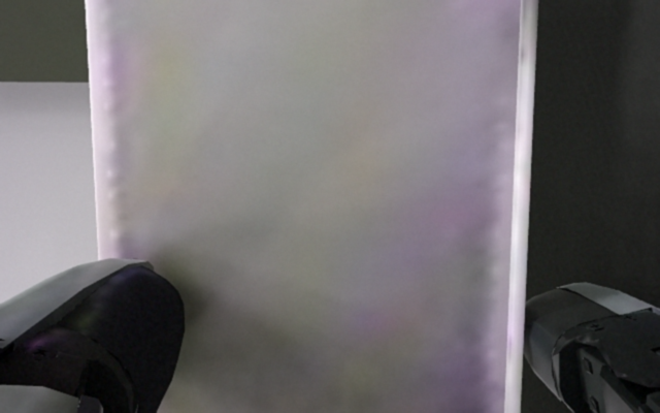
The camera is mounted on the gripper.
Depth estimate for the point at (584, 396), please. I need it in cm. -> 10.9
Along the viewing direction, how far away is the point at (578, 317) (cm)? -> 11.1
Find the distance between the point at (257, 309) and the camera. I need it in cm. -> 13.0
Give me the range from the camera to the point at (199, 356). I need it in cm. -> 13.4
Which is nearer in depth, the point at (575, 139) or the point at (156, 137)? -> point at (156, 137)
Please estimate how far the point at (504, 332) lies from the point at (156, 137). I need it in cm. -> 7.9
